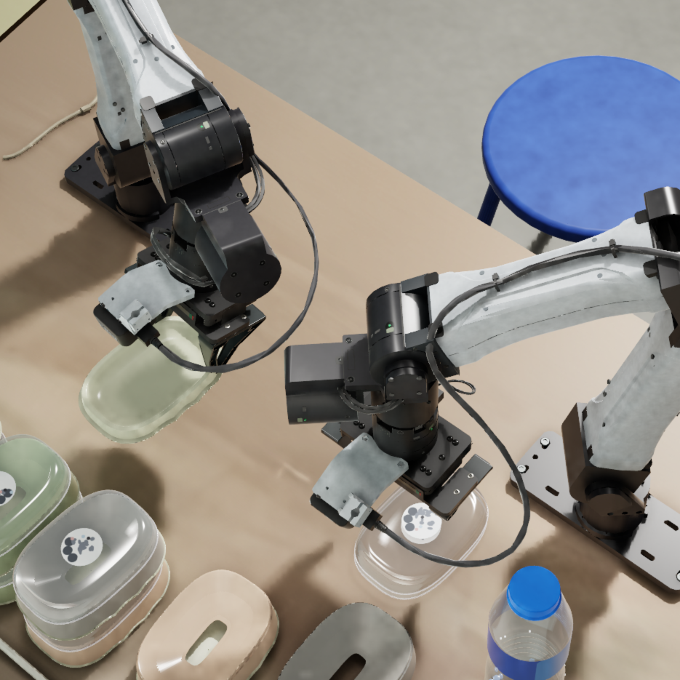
Say the depth of the surface at (234, 512). Report lengths in metres.
about 1.63 m
what is distance of the grey oval container seen at (382, 631) to the camera
Report lengths in metres.
about 1.52 m
Say how far the grey oval container seen at (382, 631) is from the peach oval container seen at (220, 678). Report lengths in metres.
about 0.15 m
Which is closer: the surface at (239, 7), the surface at (364, 389)?
the surface at (364, 389)
Between the surface at (408, 78) and the peach oval container seen at (220, 678), what's closest to the camera?
the peach oval container seen at (220, 678)
